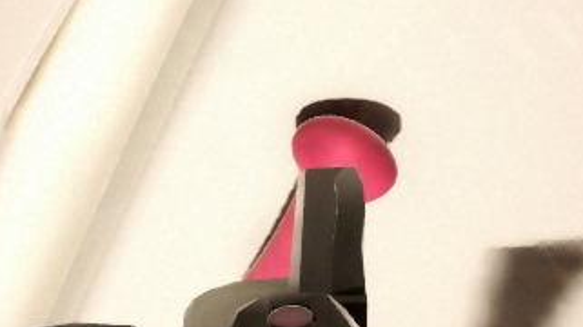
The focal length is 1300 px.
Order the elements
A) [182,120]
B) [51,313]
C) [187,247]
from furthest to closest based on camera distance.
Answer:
[51,313] > [187,247] > [182,120]

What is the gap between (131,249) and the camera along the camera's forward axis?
27.7 centimetres

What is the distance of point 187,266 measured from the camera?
0.918 feet

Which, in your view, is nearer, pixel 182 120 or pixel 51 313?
pixel 182 120

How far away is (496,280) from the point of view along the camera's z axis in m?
0.311

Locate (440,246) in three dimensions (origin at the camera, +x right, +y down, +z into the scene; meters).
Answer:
(0.034, 0.019, 0.294)

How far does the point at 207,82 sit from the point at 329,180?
0.094m

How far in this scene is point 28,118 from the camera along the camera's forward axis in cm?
27.9

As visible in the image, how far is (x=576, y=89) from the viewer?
0.268m

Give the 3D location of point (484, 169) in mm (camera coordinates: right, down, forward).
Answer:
(42, 1, 278)

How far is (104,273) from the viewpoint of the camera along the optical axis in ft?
0.934

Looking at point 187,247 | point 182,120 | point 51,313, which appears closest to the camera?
point 182,120

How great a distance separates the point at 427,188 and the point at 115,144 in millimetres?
68

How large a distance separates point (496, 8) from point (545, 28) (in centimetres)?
1.4

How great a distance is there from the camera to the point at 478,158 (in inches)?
10.84

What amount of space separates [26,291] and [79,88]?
62 millimetres

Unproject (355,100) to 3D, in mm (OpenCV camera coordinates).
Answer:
(12, -12, 252)

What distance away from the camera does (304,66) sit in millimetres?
245

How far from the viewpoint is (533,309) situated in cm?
32.5

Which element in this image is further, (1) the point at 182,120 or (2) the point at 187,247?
(2) the point at 187,247

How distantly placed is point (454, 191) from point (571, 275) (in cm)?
5.4

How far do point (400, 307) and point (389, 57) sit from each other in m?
0.083
